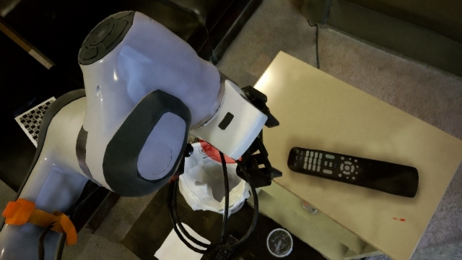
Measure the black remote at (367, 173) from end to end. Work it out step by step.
True span ≈ 23.4 cm
Edges: (287, 158), (418, 183)
Span in pixels = sqrt((418 - 287)^2 + (183 - 158)^2) = 133 px
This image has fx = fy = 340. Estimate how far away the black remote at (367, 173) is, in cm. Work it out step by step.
Distance from the camera = focal length * true span / span in pixels = 340 * 23.4 / 133 = 59.8 cm
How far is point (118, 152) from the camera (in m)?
0.31
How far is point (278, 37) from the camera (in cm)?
212.7
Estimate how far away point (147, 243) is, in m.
1.40
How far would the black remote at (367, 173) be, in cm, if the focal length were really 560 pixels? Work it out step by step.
Distance from the camera = focal length * true span / span in pixels = 560 * 23.4 / 133 = 98.5 cm
